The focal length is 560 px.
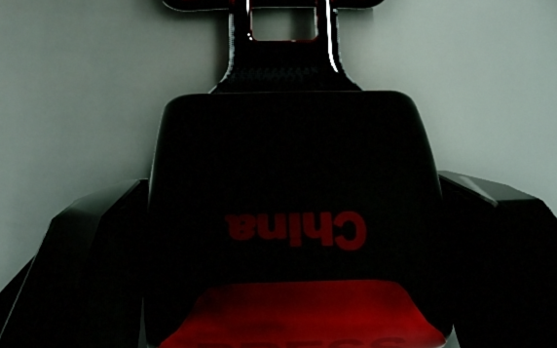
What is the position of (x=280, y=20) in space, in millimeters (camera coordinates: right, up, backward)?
(1, 35, -130)

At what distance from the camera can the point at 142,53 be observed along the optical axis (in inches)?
4.97

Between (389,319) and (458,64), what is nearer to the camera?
(389,319)

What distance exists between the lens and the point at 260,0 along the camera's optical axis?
12.5 centimetres

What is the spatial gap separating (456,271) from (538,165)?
0.044 metres

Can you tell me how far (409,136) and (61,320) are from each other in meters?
0.059

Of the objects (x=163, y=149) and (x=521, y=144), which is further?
(x=521, y=144)

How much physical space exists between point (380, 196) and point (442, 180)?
20 millimetres

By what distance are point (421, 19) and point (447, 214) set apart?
0.056 m

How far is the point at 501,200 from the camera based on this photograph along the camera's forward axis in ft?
0.265

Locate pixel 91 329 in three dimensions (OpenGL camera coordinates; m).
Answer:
(-0.022, -0.018, -0.066)

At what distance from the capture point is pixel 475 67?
0.421 feet

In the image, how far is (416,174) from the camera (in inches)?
3.49

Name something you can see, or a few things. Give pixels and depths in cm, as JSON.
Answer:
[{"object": "black seat belt extender", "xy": [352, 214], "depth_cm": 8.5}]

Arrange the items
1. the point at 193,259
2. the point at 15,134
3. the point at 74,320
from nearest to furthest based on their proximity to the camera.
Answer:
1. the point at 74,320
2. the point at 193,259
3. the point at 15,134

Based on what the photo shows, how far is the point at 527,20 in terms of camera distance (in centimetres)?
13.2

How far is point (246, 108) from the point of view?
95 mm

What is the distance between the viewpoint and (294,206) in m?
0.086
